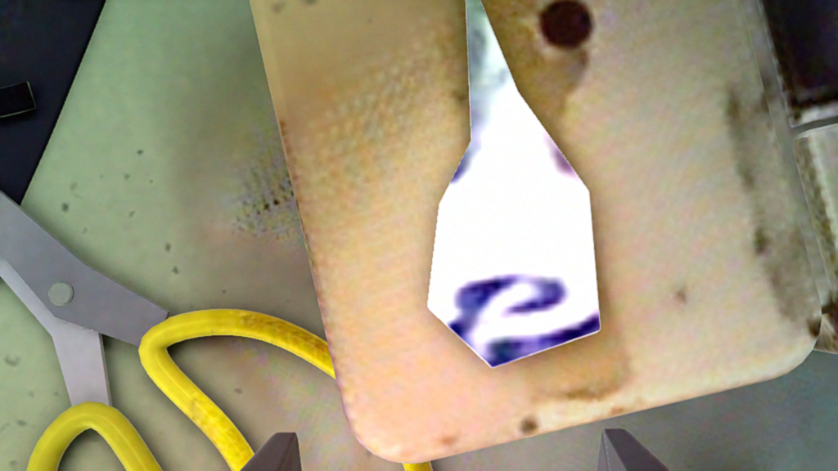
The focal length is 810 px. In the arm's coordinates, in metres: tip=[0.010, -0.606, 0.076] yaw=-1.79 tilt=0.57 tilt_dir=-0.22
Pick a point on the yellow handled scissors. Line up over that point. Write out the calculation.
Yellow handled scissors: pixel (121, 311)
Spot straight below the gripper: (445, 427)
Offset right in the image ≈ -0.101 m
Offset up in the image ≈ 0.016 m
Image right, in the arm's axes = (cos(yaw), sin(yaw)) = (cos(-1.79), sin(-1.79)) = (-0.217, -0.976)
Image up, in the arm's axes = (-sin(yaw), cos(yaw)) = (0.976, -0.217)
Move = offset right × image right + offset up × image up = -0.101 × (-0.217, -0.976) + 0.016 × (0.976, -0.217) = (0.038, 0.095) m
New position = tip + move = (0.010, -0.606) + (0.038, 0.095) = (0.048, -0.511) m
Length of the move = √(0.038² + 0.095²) = 0.102 m
Lined up before the move (within 0.02 m)? 0.102 ≥ 0.02, so no
